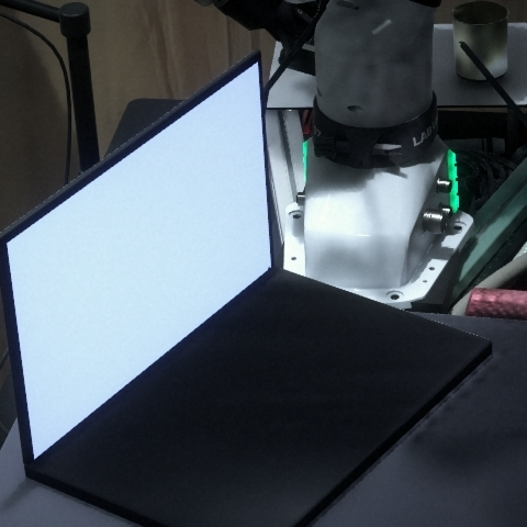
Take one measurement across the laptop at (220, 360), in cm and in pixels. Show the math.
True span ≈ 33.5 cm
Endpoints: (75, 179), (333, 501)
Apparent span = √((333 − 75)² + (501 − 179)²) = 413 px
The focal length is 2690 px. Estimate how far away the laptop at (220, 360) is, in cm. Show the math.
Distance = focal length × true span ÷ apparent span = 2690 × 33.5 ÷ 413 = 218.2 cm
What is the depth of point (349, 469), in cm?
220.3
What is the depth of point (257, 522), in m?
2.154
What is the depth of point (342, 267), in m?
2.526
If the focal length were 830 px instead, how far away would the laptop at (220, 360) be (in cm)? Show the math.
Distance = focal length × true span ÷ apparent span = 830 × 33.5 ÷ 413 = 67.3 cm
